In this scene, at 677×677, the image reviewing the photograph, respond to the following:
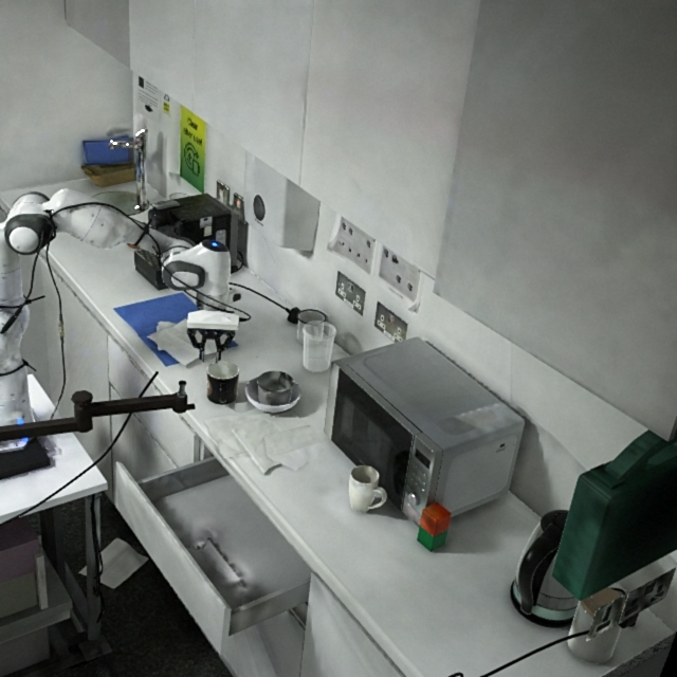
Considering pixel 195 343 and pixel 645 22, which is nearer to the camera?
pixel 645 22

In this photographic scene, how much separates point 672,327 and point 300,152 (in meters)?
1.157

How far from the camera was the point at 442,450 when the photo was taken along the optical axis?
7.431 feet

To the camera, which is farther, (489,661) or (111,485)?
(111,485)

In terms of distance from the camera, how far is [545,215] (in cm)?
179.5

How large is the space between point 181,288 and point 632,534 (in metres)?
1.300

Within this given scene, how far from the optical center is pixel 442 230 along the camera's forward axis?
2084 millimetres

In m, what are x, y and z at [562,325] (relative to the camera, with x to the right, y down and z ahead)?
(0.419, -0.025, 1.833)

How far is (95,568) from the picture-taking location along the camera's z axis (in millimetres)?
2812

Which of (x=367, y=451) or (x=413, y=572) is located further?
(x=367, y=451)

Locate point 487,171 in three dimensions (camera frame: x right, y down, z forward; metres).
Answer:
(0.285, -0.320, 1.881)

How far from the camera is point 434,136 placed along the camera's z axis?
6.684 feet

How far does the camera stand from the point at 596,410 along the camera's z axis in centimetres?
223.4

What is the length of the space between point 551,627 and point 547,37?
1.256 meters

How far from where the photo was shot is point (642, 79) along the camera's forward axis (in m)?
1.563

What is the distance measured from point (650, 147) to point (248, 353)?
5.446 ft

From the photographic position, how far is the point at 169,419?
2.861 metres
